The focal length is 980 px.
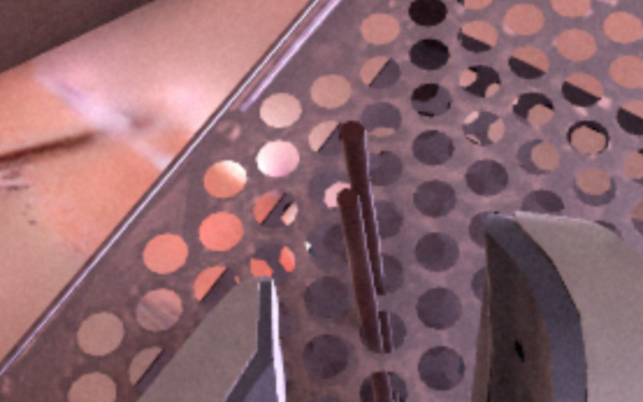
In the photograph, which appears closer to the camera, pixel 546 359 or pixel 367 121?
pixel 546 359

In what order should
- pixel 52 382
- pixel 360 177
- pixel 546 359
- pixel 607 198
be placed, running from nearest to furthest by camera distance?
1. pixel 546 359
2. pixel 360 177
3. pixel 52 382
4. pixel 607 198

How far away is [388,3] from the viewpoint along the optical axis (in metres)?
0.202

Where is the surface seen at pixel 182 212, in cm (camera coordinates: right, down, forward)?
(-2.5, 0.2, 18.0)

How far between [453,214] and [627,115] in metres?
0.079

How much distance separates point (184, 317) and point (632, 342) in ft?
0.336

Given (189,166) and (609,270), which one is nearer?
(609,270)

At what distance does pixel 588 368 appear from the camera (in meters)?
0.079

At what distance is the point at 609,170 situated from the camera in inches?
7.04

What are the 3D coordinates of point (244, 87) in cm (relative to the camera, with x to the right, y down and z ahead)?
(-1.5, -2.2, 19.3)

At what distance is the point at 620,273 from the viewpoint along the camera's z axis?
8.7 cm

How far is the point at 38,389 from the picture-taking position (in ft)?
0.541

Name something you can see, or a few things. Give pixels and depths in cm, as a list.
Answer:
- dark brown rod (365, 286): 15.1 cm

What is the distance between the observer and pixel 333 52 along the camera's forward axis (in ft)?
0.646

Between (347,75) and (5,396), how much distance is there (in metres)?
0.086

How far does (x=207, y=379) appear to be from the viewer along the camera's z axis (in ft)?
0.342

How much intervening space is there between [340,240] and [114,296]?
0.325 ft

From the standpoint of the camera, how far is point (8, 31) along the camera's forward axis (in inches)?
11.66
